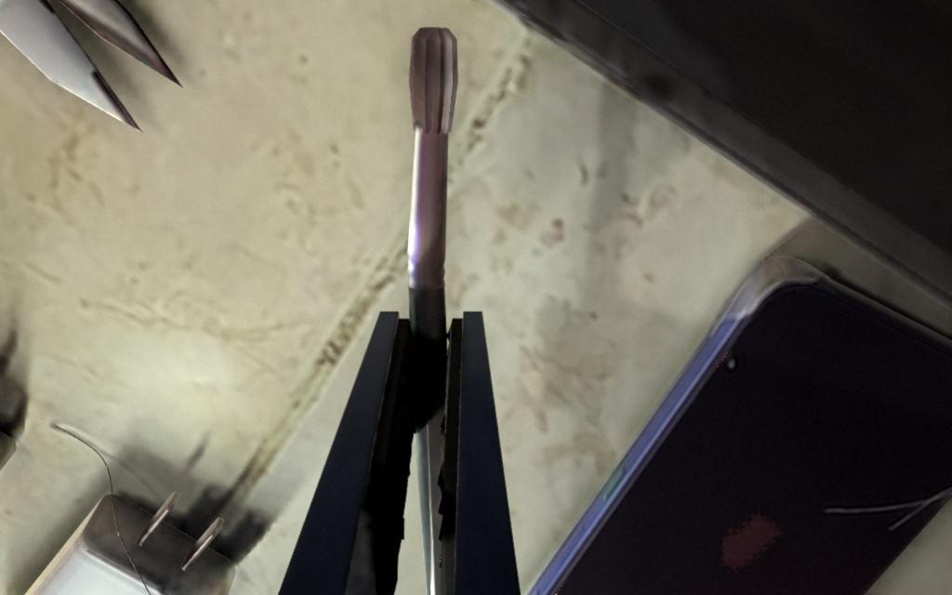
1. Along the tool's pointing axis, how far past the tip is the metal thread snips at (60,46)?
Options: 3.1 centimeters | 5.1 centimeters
3.1 centimeters
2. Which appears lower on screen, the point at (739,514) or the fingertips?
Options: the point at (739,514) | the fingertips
the point at (739,514)
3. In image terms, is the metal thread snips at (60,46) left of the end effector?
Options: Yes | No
Yes
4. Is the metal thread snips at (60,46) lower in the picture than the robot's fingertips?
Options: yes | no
no
